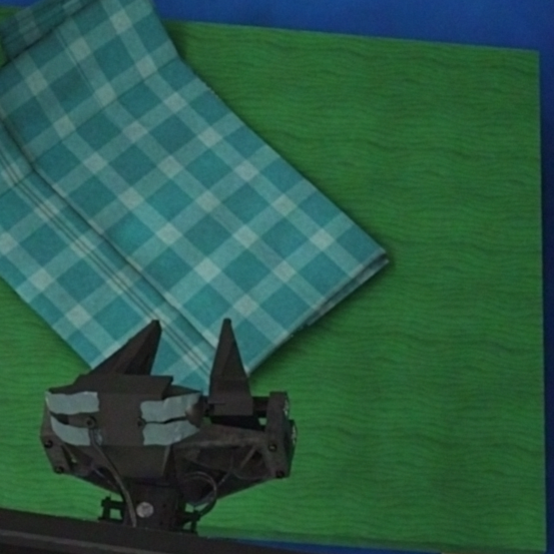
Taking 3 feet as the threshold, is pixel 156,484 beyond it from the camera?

yep

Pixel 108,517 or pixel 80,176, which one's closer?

pixel 108,517

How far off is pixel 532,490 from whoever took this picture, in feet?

roughly 5.3 feet

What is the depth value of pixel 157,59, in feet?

roughly 5.7 feet

